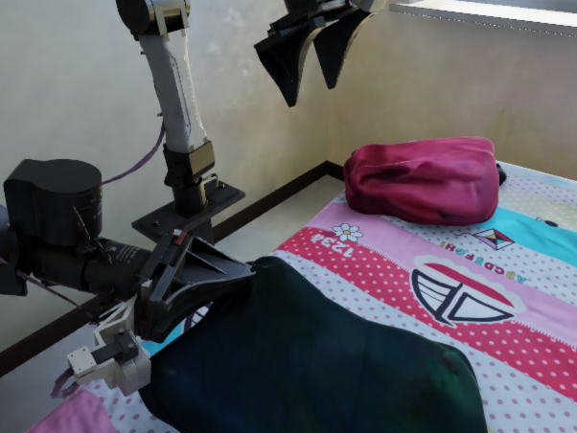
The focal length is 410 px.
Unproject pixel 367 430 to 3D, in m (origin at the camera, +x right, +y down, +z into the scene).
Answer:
(0.085, 0.229, 0.427)

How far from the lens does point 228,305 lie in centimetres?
44.7

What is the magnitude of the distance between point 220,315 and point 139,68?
0.889 m

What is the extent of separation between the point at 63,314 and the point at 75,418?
0.818m

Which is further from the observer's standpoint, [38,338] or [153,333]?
[38,338]

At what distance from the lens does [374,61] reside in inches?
62.76

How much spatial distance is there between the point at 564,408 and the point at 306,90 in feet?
4.616

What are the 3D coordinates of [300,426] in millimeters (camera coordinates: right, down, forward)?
(13, 220, 418)

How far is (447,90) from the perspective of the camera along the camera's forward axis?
145.3 cm

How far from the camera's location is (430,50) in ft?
4.696

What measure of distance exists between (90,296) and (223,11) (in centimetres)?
95.4

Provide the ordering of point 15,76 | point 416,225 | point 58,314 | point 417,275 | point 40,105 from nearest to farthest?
point 417,275 → point 416,225 → point 15,76 → point 40,105 → point 58,314

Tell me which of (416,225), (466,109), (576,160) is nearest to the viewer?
(416,225)

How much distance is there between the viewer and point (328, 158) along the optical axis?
1.978 meters

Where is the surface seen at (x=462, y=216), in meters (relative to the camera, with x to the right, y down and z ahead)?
(0.335, 0.000, 0.780)

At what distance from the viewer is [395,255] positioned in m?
0.745

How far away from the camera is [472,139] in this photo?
3.003 feet

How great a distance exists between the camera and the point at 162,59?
0.649m

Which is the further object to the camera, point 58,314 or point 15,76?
point 58,314

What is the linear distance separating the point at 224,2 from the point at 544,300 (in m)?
1.127

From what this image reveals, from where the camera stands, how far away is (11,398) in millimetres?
1062

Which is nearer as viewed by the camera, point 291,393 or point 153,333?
point 153,333

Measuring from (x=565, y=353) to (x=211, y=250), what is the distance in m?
0.521
